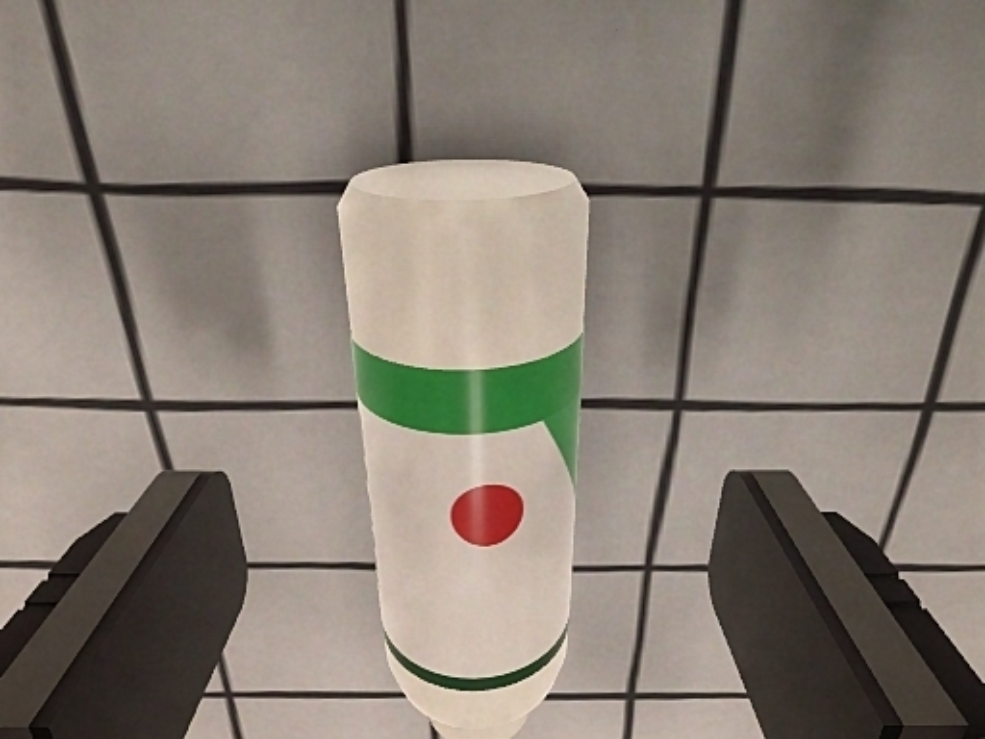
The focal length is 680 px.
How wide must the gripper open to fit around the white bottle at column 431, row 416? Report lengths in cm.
3.1 cm.

